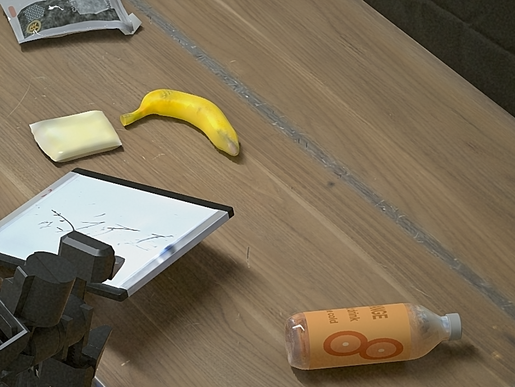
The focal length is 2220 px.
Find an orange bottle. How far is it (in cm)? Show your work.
Position in the image: (306, 348)
Opposite edges: (285, 342), (449, 327)
Size in pixels = √((449 − 285)² + (342 − 327)²) = 165 px
Actual size ≈ 19.8 cm
Distance from the camera = focal length × actual size ÷ size in pixels = 2220 × 19.8 ÷ 165 = 266.4 cm
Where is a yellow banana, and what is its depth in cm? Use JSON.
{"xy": [185, 107], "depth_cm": 298.2}
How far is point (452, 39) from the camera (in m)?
3.10
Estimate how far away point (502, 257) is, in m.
2.83
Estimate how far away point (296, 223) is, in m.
2.86
